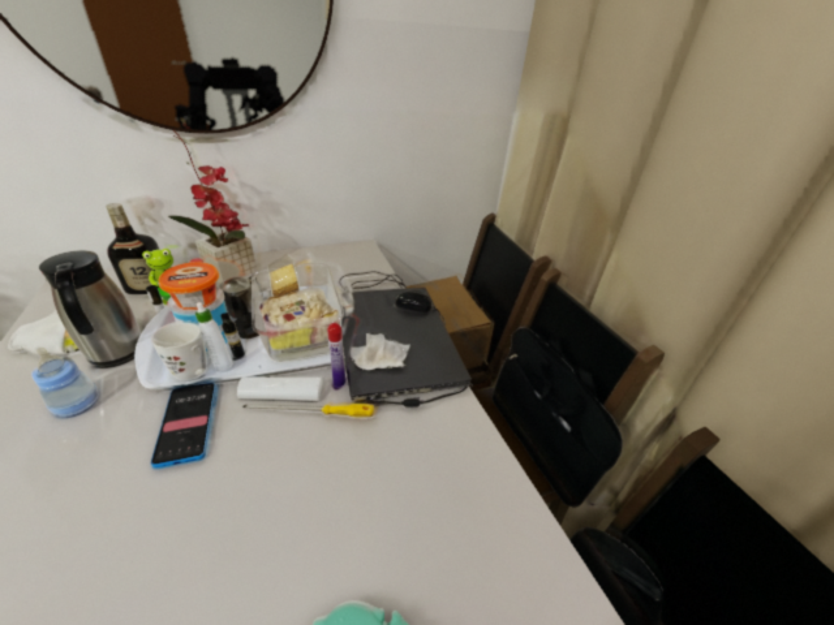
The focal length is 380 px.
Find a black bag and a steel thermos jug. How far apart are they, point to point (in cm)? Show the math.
Black bag: at (562, 431), depth: about 91.5 cm
Steel thermos jug: at (103, 331), depth: about 74.7 cm
Difference across the image: about 98.8 cm
Depth difference = 91.5 - 74.7 = 16.8 cm
Total distance = sqrt(difference across the image^2 + depth difference^2) = sqrt(98.8^2 + 16.8^2) = 100.2 cm
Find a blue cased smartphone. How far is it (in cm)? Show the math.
Position in the image: (188, 429)
Edge pixels: (161, 421), (209, 429)
Apparent span = sqrt((209 - 161)^2 + (429 - 421)^2) = 49 px
Actual span: about 8.9 cm
Distance = focal length * actual span / apparent span = 380 * 8.9 / 49 = 69.0 cm
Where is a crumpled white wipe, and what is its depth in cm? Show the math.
Position in the image: (381, 349)
Edge pixels: (350, 351), (406, 351)
Apparent span = 406 - 350 = 56 px
Actual span: about 12.0 cm
Distance = focal length * actual span / apparent span = 380 * 12.0 / 56 = 81.4 cm
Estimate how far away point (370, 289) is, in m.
1.086
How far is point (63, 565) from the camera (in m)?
0.501
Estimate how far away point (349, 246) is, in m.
1.299
